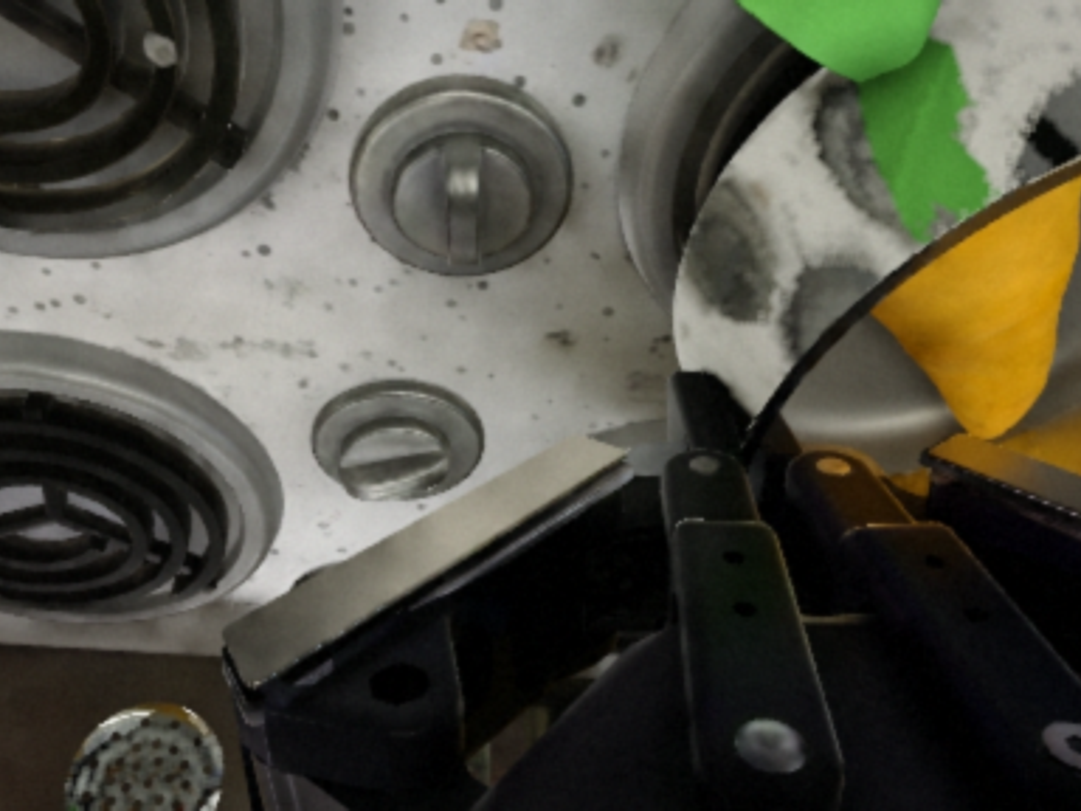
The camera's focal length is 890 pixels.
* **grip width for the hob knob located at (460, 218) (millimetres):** 34
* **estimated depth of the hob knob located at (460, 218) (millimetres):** 200
